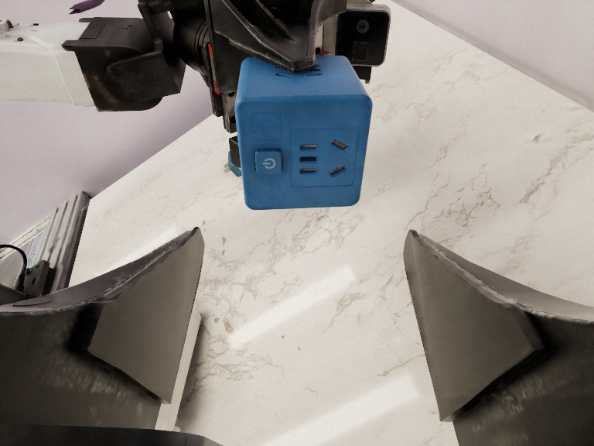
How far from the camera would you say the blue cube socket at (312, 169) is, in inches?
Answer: It's about 7.1 inches away.
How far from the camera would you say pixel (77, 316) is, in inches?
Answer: It's about 3.0 inches away.
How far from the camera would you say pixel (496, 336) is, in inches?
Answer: It's about 3.2 inches away.
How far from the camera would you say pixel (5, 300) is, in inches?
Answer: It's about 22.2 inches away.
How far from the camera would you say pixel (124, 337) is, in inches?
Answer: It's about 3.5 inches away.
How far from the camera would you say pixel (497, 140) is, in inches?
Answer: It's about 14.2 inches away.
